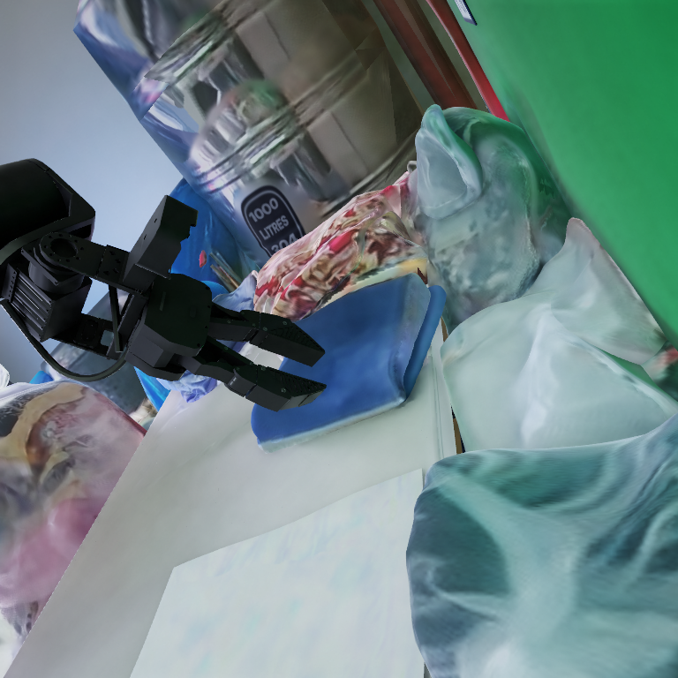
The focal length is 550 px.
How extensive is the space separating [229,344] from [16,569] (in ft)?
1.826

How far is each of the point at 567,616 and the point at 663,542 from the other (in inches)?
1.97

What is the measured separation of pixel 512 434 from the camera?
497mm

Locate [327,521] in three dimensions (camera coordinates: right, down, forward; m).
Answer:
(-0.010, 0.164, 0.500)

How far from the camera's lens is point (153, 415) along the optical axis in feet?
7.771

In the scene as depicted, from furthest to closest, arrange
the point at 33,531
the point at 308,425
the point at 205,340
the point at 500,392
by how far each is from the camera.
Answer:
1. the point at 33,531
2. the point at 308,425
3. the point at 500,392
4. the point at 205,340

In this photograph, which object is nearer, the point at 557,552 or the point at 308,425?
the point at 557,552

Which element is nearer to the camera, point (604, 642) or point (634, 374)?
point (604, 642)

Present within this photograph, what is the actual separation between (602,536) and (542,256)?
18.77 inches

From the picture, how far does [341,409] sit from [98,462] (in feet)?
2.051

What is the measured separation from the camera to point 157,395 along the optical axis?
187.4cm

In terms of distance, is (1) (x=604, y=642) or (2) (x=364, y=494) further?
(2) (x=364, y=494)

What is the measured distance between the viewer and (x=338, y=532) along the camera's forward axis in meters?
0.480

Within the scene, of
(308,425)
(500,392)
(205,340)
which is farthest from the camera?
(308,425)

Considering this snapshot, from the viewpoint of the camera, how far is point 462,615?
246 millimetres

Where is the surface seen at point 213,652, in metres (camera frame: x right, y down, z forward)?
(-0.104, 0.260, 0.459)

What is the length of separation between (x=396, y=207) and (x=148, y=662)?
0.645 metres

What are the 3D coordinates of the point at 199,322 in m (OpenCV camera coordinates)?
(-0.122, -0.014, 0.485)

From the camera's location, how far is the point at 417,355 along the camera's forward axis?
2.012ft

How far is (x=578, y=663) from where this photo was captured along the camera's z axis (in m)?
0.206

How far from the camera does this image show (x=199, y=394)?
998mm

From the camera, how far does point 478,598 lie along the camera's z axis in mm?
246
